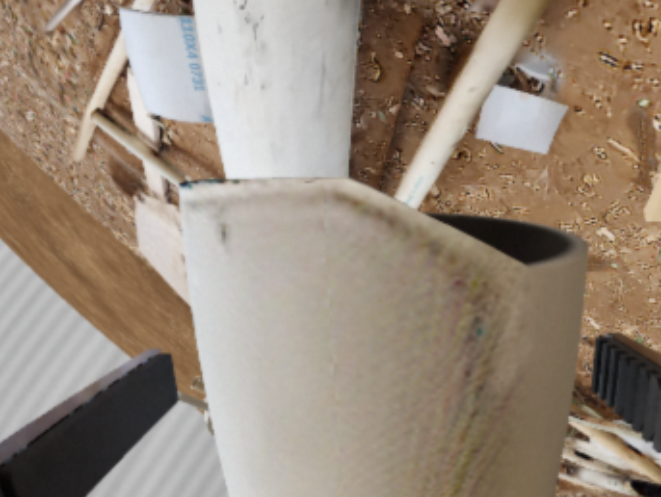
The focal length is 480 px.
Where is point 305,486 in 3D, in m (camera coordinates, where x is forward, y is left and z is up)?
(0.068, 0.005, -0.037)

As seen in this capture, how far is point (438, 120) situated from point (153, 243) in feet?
2.498

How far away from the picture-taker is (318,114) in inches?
13.27

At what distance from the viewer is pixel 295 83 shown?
307mm

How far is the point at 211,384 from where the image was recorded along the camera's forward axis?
8.1 centimetres

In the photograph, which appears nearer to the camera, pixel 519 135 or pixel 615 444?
pixel 519 135

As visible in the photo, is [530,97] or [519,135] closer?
[530,97]

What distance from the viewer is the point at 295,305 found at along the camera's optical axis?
0.062 metres

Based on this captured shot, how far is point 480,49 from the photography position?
0.289m

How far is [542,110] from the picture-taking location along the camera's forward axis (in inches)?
12.20

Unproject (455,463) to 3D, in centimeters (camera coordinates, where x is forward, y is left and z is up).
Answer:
(6.3, -1.8, -3.1)

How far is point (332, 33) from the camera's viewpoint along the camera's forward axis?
0.289 metres

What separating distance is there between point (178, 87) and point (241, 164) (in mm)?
178

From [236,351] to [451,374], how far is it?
3.2cm

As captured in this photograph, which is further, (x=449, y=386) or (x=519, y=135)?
(x=519, y=135)

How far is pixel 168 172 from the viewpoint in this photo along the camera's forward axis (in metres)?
0.662

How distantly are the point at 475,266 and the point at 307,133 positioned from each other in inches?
11.93
